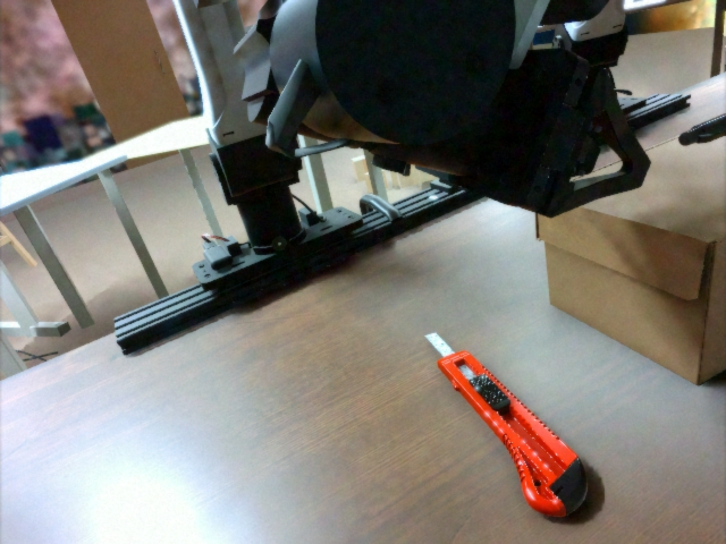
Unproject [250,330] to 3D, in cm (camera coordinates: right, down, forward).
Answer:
(-11.4, 5.9, 50.0)

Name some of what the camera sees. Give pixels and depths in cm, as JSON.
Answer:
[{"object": "red box cutter", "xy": [566, 468], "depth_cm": 27.0}]

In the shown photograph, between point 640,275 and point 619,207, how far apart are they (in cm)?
4.6

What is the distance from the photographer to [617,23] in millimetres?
623

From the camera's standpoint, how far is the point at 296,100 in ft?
0.425

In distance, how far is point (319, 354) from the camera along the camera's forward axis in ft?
1.429

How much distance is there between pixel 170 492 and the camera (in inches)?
13.16

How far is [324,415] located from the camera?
0.365 m

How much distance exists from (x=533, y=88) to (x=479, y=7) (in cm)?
9.1

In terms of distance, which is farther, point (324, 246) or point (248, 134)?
point (324, 246)

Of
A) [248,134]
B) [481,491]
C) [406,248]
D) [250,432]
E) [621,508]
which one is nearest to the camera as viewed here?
[621,508]

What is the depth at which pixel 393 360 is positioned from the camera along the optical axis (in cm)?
40.3

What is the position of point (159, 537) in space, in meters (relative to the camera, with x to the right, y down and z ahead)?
(-0.125, 0.163, 0.304)

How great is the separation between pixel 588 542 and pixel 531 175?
18.1cm

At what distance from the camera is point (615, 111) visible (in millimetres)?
234

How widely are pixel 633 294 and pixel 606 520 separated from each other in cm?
14.7

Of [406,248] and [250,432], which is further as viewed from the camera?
[406,248]

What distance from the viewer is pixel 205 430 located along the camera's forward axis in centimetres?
38.2
